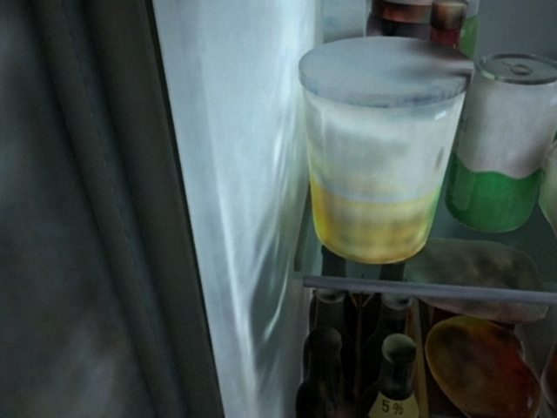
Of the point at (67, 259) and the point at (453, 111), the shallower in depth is the point at (67, 259).
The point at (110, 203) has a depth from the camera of 16.1 cm.
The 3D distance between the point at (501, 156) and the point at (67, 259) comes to 29.4 cm.
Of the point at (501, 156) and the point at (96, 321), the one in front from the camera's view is the point at (96, 321).
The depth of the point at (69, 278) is 14.9 cm.
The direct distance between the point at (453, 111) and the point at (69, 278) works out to 24.0 cm.
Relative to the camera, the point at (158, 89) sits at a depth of 15.4 cm.
